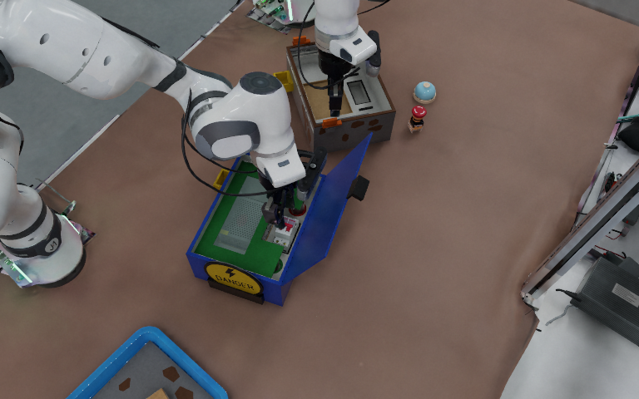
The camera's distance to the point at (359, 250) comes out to 1.3 metres.
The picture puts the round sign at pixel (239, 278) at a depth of 1.2 metres.
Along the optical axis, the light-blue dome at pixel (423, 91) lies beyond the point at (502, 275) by 0.3 metres.
